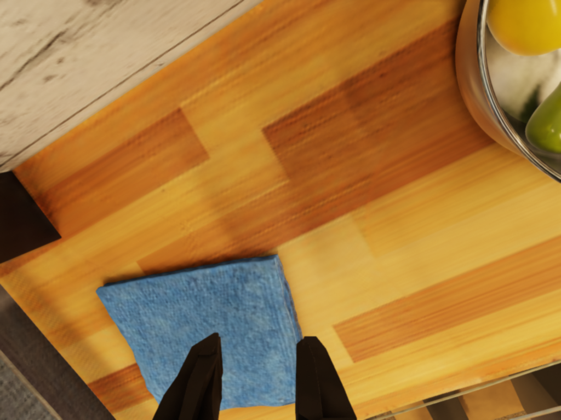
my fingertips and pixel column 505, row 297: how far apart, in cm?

Approximately 13.9 cm.

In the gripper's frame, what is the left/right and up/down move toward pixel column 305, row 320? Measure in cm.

Right by 2.4 cm; down by 2.1 cm.

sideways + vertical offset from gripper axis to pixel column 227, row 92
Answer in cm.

Left by 1.7 cm; up by 10.7 cm.

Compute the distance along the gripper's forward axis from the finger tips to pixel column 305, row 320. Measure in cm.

Approximately 5.3 cm.

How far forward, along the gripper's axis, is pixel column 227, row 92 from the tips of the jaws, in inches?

Approximately 2.4 in.

